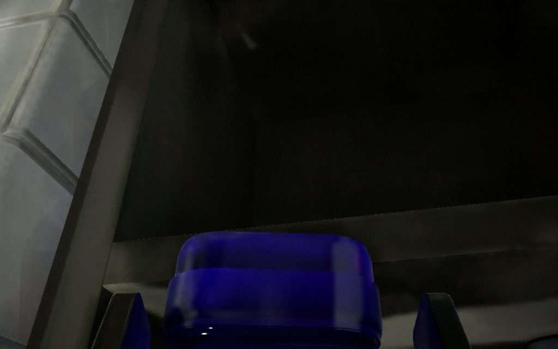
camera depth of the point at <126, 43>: 26 centimetres
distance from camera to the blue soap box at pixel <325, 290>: 13 centimetres
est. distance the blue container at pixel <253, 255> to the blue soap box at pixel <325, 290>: 2 centimetres
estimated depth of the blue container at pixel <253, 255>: 13 centimetres
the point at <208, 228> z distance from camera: 30 centimetres
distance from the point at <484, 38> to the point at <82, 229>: 35 centimetres
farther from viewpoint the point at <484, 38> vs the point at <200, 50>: the point at <484, 38>
